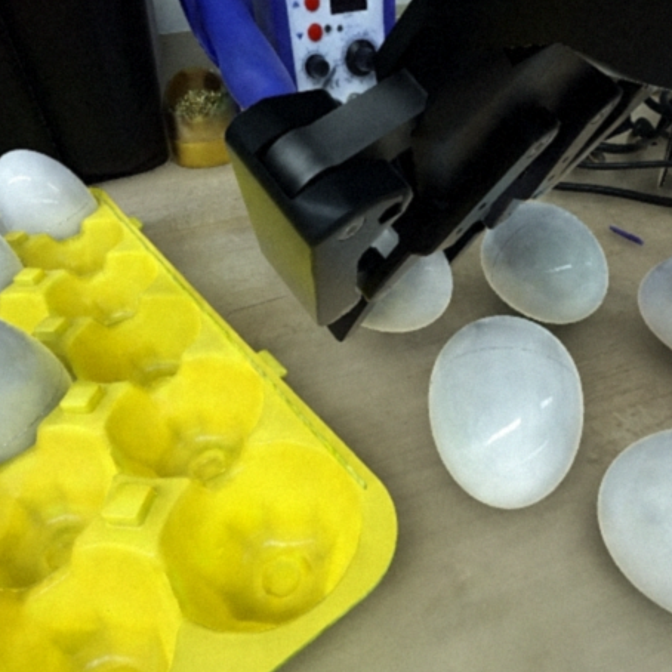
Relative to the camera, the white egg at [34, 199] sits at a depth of 26 cm.
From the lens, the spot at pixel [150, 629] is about 13 cm away.
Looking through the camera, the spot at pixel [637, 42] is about 7 cm away.
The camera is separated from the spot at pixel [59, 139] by 39 cm.
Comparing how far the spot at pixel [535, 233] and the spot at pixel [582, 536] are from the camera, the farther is the spot at pixel [535, 233].
